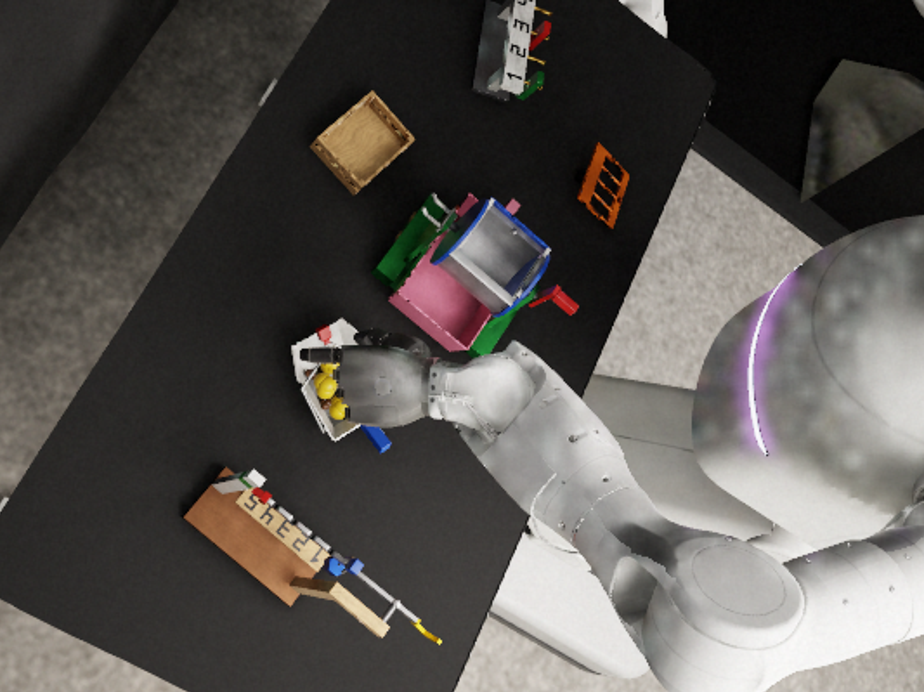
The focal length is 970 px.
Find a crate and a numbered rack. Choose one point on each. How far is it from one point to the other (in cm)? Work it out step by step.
Crate: at (364, 144), depth ~ 133.5 cm
Numbered rack: at (500, 28), depth ~ 145.1 cm
Difference in the image plane ~ 28.0 cm
Depth difference = 145.1 - 133.5 = 11.6 cm
Distance = sqrt(difference in the image plane**2 + depth difference**2) = sqrt(28.0**2 + 11.6**2) = 30.3 cm
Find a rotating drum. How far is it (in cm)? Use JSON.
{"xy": [496, 250], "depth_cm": 128.7}
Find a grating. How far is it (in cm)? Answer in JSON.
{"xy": [585, 191], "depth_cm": 142.7}
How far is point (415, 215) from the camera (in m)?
1.32
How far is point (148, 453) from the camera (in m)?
1.16
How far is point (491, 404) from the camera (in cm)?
95.3
